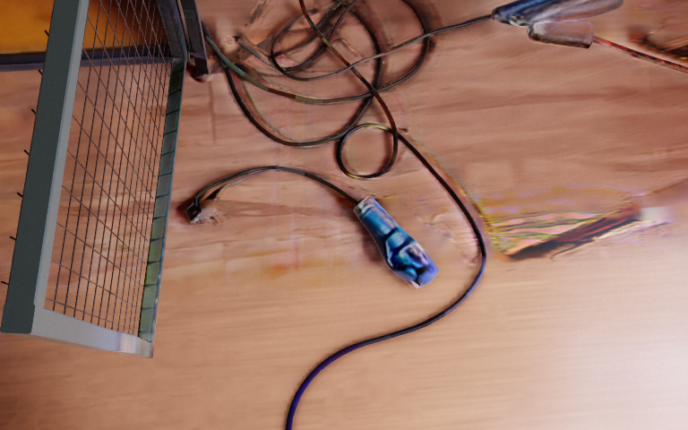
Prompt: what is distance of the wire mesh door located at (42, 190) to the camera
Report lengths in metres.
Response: 0.58m.

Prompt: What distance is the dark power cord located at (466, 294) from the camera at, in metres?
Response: 1.38m.

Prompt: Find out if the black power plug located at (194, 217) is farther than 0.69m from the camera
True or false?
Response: True.

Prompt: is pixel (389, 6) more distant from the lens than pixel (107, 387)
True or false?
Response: True.

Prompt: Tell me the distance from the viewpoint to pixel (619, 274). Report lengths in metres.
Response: 1.43m.

